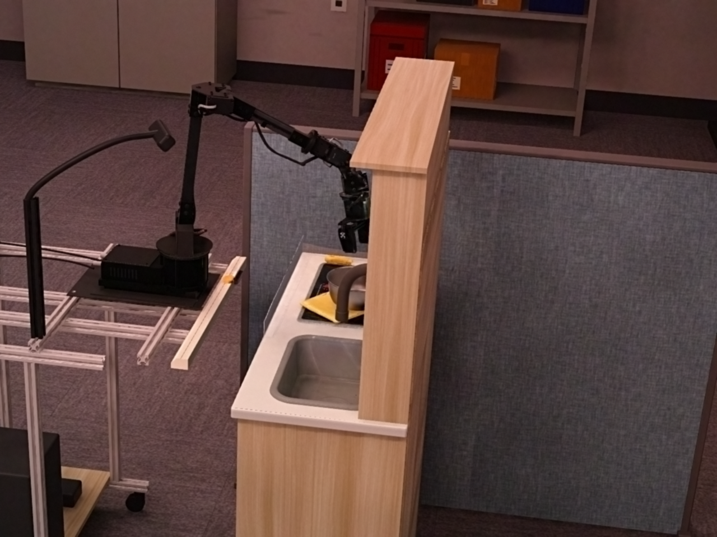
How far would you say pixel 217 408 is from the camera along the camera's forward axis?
3273 millimetres

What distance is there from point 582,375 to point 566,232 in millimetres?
332

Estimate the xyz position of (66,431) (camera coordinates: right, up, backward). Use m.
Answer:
(-0.725, -0.405, -3.131)

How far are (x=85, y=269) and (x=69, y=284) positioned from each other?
0.120m

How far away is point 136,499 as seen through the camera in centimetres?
281.3

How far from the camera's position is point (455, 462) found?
9.367 feet

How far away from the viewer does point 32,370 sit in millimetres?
2198

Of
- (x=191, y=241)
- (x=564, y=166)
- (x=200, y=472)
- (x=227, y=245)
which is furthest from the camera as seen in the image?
(x=227, y=245)

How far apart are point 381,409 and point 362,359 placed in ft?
0.299

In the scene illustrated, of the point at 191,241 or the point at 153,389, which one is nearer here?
the point at 191,241

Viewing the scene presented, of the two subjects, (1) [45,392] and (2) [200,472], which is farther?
(1) [45,392]

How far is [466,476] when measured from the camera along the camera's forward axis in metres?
2.865

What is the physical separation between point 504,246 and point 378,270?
79.0 cm

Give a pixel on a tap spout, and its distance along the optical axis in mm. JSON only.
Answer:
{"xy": [343, 301], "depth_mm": 2142}

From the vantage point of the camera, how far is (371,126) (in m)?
1.986

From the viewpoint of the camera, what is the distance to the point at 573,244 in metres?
2.614

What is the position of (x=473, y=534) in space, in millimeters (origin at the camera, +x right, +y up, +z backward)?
(258, -596, -2822)

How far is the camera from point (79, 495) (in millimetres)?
2714
